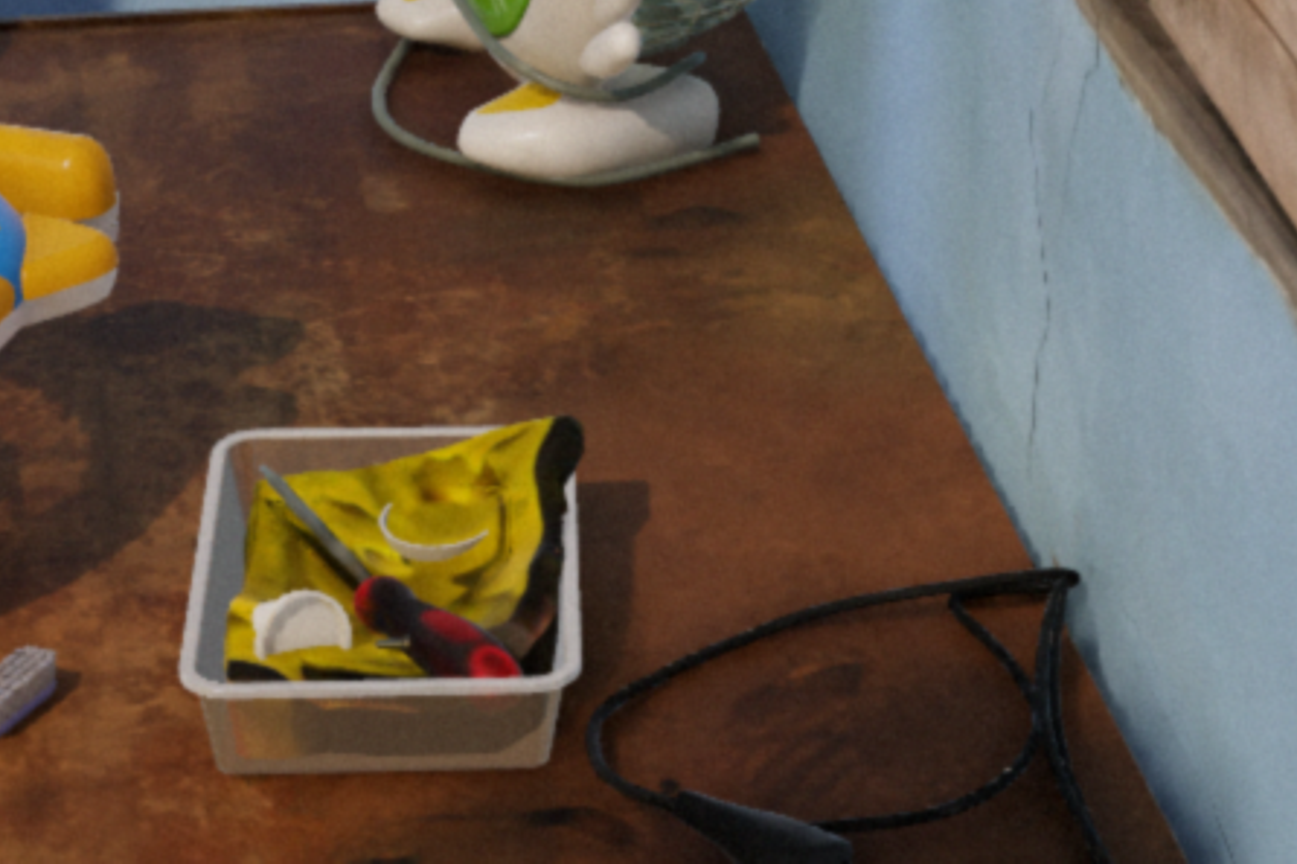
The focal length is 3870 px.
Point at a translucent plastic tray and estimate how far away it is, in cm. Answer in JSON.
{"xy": [338, 708], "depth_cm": 113.2}
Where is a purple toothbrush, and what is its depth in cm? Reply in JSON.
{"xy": [7, 708], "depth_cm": 115.4}
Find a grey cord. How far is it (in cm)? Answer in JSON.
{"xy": [687, 161], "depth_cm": 157.2}
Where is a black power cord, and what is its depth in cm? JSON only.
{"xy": [769, 839], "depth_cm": 108.4}
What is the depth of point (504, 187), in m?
1.551
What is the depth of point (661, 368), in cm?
140.7
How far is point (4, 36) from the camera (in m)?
1.677
